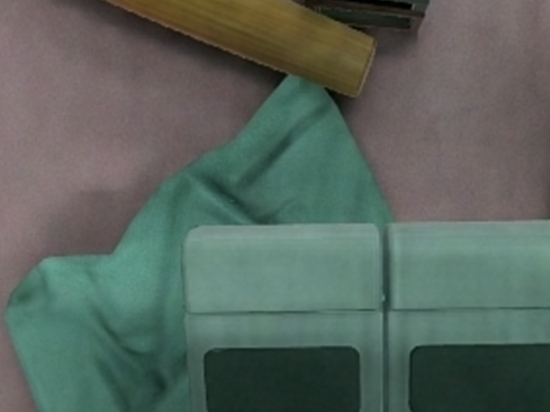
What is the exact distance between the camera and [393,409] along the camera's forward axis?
63mm

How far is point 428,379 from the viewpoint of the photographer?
61 mm

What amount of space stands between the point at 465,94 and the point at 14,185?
23.4cm

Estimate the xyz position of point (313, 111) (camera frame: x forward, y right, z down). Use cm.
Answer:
(21.4, 2.2, -4.2)

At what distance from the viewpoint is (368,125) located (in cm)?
22.2

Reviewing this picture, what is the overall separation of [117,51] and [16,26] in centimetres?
5.0

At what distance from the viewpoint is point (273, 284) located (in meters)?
0.065

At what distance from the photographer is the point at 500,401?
0.059 metres

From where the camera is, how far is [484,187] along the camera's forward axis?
0.697 feet

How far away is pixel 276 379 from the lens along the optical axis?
2.56 inches

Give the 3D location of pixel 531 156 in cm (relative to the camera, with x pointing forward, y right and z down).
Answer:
(20.8, 13.1, -2.4)

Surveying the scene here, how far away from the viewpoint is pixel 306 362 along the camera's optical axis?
0.064 metres

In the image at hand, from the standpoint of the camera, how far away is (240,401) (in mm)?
66

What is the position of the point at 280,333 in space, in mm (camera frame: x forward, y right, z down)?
(65, 2, 20)

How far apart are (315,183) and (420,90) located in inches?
2.76

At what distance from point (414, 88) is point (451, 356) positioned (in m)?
0.182
